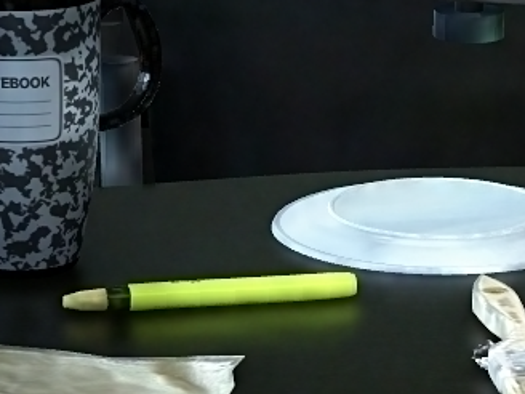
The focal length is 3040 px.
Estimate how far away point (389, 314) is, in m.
1.60
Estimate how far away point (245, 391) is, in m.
1.48
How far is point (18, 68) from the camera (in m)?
1.59
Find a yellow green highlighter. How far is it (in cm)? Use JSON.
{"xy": [244, 292], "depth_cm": 160.5}
